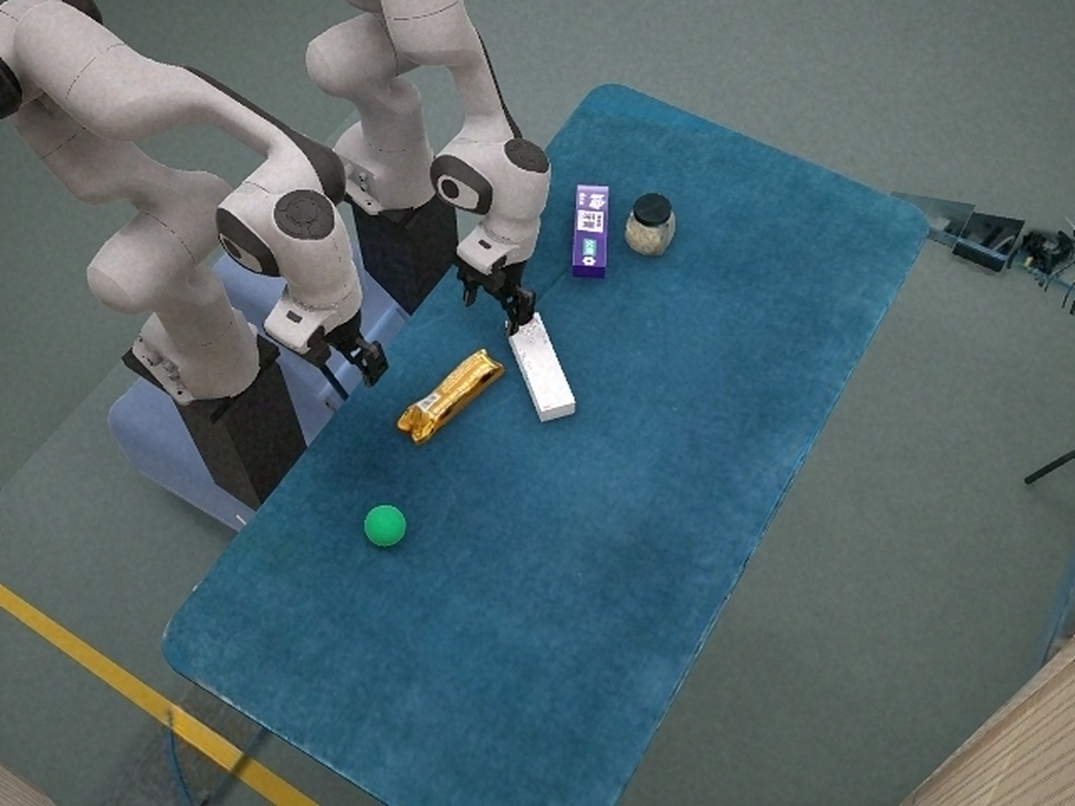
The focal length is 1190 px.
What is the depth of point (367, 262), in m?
2.401
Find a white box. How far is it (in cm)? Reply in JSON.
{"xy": [536, 376], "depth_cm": 198.7}
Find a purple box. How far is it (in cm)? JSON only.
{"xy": [590, 264], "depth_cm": 210.9}
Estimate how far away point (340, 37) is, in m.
1.875
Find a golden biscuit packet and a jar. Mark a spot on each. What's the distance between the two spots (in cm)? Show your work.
Golden biscuit packet: pixel (461, 392), depth ≈ 197.9 cm
Jar: pixel (649, 239), depth ≈ 211.3 cm
Offset in the image plane ≈ 42.6 cm
Depth offset = 211.3 - 197.9 = 13.4 cm
Distance = sqrt(offset in the image plane^2 + depth offset^2) = sqrt(42.6^2 + 13.4^2) = 44.7 cm
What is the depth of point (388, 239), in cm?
227.0
